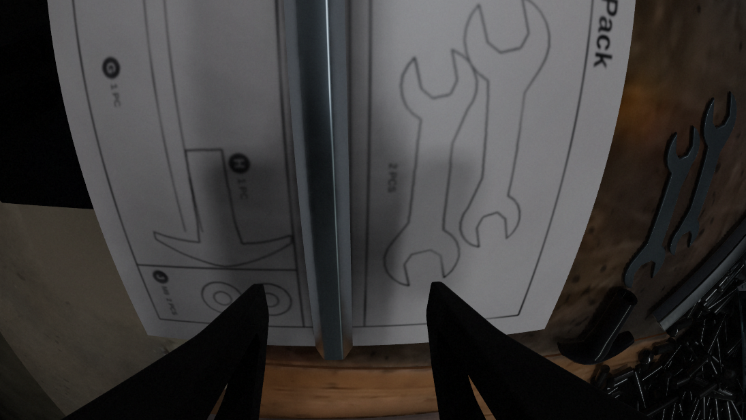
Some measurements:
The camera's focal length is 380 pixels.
The sideways correction needed to align the end effector with the wrench located at [654, 244] is 17 cm to the right.
Along the gripper's pointing direction, the wrench located at [654, 244] lies ahead of the fingertips by 5 cm.
In the left-right direction, the black t-shaped handle located at [600, 349] is displaced from the claw by 16 cm to the right.
With respect to the gripper tips, the lateral displacement of pixel [561, 282] is 11 cm to the right.
